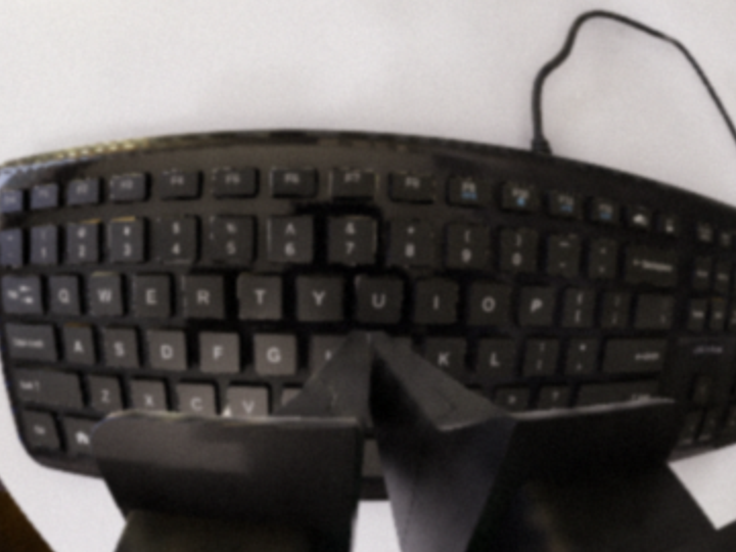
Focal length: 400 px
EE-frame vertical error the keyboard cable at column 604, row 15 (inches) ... 5 up
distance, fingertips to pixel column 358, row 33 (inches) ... 5
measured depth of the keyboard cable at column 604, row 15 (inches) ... 5
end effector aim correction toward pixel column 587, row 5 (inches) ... 5 to the right, 6 up
